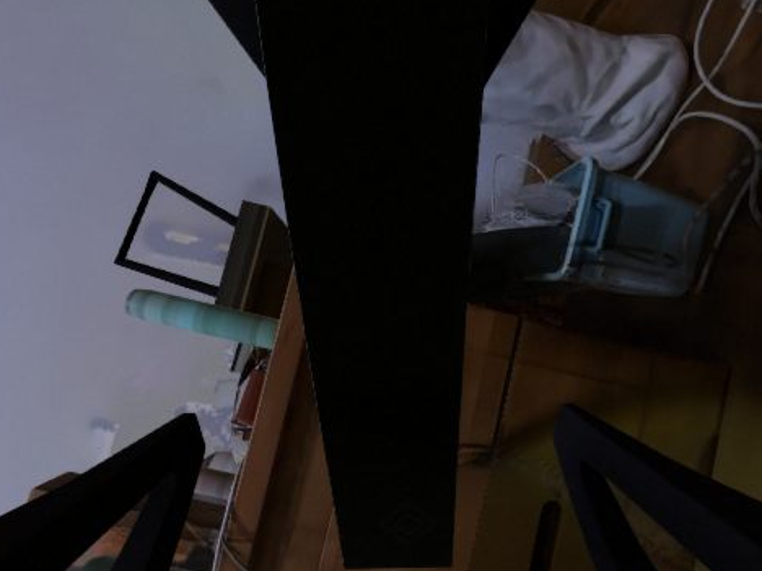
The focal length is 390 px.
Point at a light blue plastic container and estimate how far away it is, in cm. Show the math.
Location: (652, 228)
Opposite edges: (582, 282), (599, 167)
Size in pixels = √((599 - 582)² + (282 - 167)²) = 116 px
Real size ≈ 13.7 cm
Depth = focal length · real size / size in pixels = 390 · 13.7 / 116 = 46.1 cm
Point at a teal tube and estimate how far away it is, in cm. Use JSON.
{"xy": [212, 316], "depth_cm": 38.9}
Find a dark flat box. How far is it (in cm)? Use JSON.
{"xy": [240, 282], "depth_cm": 48.8}
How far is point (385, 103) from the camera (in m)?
0.08
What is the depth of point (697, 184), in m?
0.52
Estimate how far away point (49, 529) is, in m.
0.06
